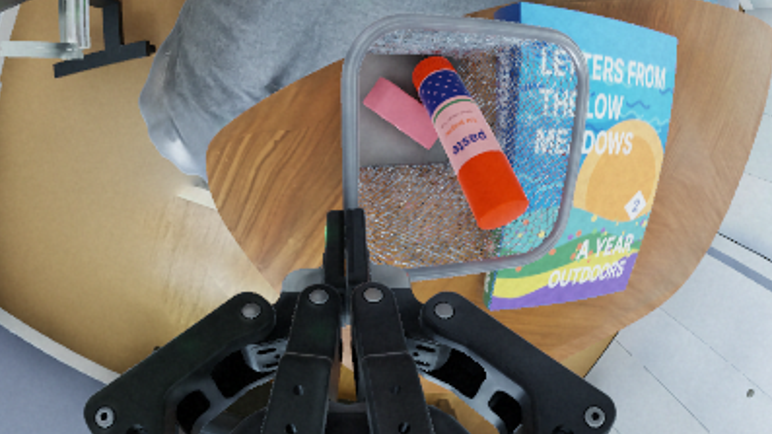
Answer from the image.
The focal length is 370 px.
how far forward must the claw go to be level with the pink eraser
[A] 10.7 centimetres
[B] 21.6 centimetres
A
If the gripper were to line up with the glue stick at pixel 471,152, would it shift left or right?
[A] right
[B] left
A
In the wrist camera image, what side-to-side and up-down translation aligns the tool tip with the pink eraser (cm)?
right by 2.0 centimetres, up by 1.4 centimetres
How much distance separates the camera from the glue stick at pixel 471,152?
[A] 25.4 centimetres
[B] 17.3 centimetres
[C] 8.1 centimetres
[D] 11.8 centimetres
B
The glue stick at pixel 471,152: how far above or below the gripper axis, as the wrist camera sees it (cm)?
up by 1.1 centimetres
